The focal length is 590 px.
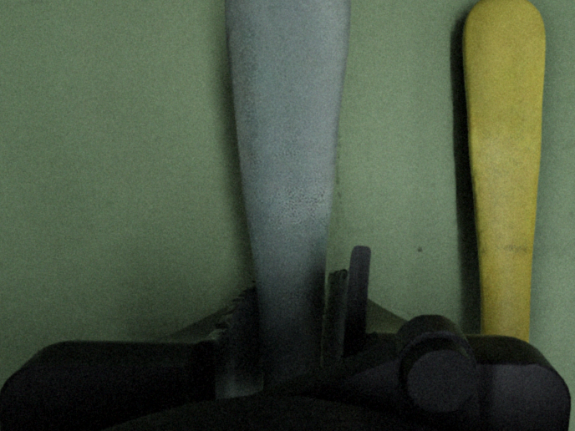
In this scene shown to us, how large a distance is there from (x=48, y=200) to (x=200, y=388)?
12.7cm

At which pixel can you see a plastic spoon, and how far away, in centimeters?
[282,34], 10.4 centimeters

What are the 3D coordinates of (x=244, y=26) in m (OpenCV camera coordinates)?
(-0.008, -0.033, 0.105)

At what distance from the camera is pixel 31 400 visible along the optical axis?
67mm

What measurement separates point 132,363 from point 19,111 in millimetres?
148

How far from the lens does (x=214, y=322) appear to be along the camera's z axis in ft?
0.36

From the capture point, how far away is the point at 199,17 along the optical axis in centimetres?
18.6

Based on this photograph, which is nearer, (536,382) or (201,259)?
(536,382)

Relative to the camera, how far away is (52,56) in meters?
0.19

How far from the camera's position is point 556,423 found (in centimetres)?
6.3

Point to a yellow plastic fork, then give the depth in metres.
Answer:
[500,58], 0.161 metres

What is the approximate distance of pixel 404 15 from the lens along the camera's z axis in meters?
0.18

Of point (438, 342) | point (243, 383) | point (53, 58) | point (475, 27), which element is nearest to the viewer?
point (438, 342)

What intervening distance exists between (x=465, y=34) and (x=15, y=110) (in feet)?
0.45

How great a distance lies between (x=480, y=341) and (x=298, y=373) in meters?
0.06

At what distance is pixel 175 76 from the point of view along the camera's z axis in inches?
7.27

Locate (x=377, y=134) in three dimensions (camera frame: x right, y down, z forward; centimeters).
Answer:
(2.7, -2.4, 17.4)

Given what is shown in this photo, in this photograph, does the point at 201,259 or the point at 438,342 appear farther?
the point at 201,259

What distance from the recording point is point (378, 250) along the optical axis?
0.17 meters
